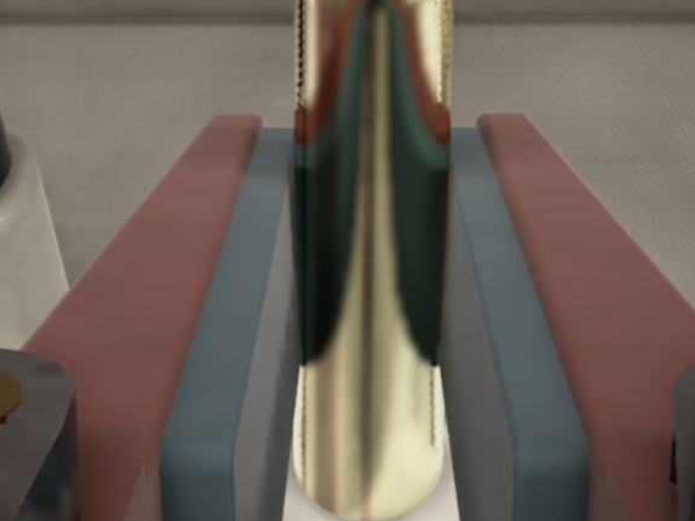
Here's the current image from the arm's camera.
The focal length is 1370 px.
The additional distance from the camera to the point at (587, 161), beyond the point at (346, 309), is 12 cm.
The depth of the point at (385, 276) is 10 cm.
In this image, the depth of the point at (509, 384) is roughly 6 cm.
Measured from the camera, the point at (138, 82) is 24 cm away.
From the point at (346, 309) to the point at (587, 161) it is 13 cm.
